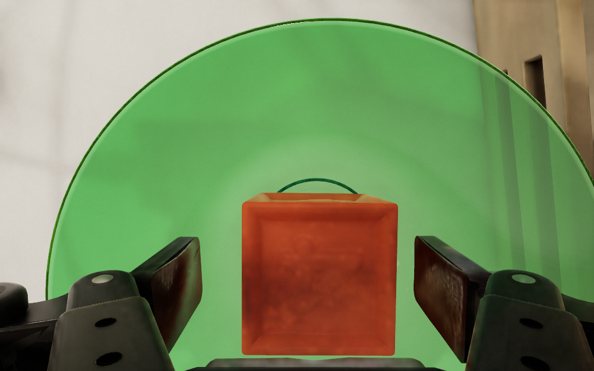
Is the point at (x=105, y=40) at a shallower depth than the point at (x=379, y=311)? Yes or no?
Answer:
no
Report the depth value at the orange block near (x=299, y=250). (Unit: m)
Answer:
0.119 m
Check: the point at (x=438, y=257) nearer than 0.15 m to camera? Yes or no?
Answer:
yes
The point at (x=444, y=309) nearer to the lens than the point at (x=491, y=59)? Yes or no?
Answer:
yes
The orange block near (x=299, y=250) and the point at (x=390, y=218): distance in m?
Answer:
0.033 m
